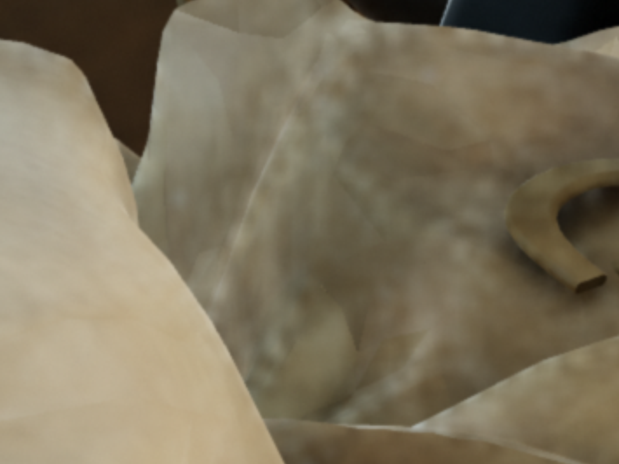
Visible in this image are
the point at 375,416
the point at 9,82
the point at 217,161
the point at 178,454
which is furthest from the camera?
the point at 217,161

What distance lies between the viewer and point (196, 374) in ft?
1.58

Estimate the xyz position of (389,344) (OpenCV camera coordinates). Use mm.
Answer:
(14, 19, 647)

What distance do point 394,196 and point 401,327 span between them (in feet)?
0.08

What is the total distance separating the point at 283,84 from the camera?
69.2 centimetres

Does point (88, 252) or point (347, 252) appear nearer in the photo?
point (88, 252)

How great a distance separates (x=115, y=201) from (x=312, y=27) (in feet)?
0.60

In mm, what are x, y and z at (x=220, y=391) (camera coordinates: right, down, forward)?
(-11, 20, 482)

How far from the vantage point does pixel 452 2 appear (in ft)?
2.55

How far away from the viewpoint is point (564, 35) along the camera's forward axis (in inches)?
29.82

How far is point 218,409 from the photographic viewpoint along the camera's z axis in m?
0.48

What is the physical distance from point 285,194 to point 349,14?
0.05 meters

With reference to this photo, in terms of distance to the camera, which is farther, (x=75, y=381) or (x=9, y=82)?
(x=9, y=82)

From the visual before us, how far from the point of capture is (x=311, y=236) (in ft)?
2.16

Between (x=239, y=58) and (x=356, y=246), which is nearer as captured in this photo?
(x=356, y=246)

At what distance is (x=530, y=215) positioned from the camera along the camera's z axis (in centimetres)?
63.9

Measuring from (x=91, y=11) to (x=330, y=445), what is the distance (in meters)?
0.40

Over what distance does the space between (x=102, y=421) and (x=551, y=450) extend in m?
0.11

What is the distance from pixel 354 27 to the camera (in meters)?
0.69

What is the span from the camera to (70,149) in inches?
20.67

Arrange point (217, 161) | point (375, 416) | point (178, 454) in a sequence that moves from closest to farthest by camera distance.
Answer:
1. point (178, 454)
2. point (375, 416)
3. point (217, 161)

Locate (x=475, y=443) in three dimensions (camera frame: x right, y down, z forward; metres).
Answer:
(0.024, 0.030, 0.546)
